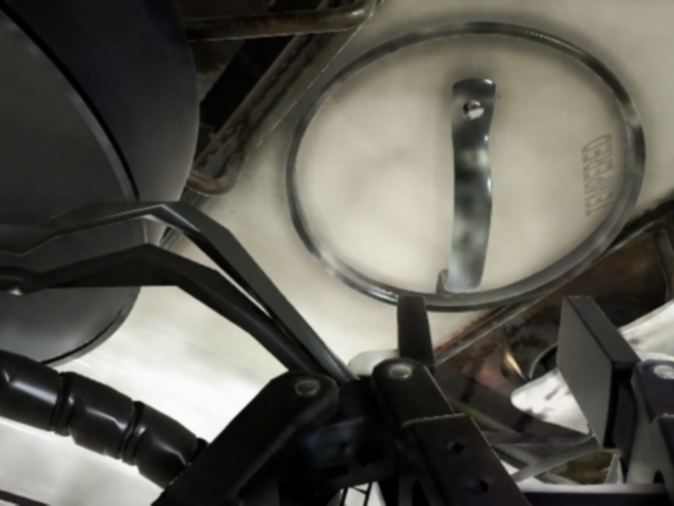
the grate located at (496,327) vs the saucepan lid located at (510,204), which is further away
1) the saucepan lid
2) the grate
2
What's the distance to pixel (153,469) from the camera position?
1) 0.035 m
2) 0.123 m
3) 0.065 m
2
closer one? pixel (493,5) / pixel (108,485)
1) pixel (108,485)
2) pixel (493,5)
2
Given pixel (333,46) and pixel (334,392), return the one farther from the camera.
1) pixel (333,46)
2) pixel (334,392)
1
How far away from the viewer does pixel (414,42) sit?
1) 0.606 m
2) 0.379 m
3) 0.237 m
3
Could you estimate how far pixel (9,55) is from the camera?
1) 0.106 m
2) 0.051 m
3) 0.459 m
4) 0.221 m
4
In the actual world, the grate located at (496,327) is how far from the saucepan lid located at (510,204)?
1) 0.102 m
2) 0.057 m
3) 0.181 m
1
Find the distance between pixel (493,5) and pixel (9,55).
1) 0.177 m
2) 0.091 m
1
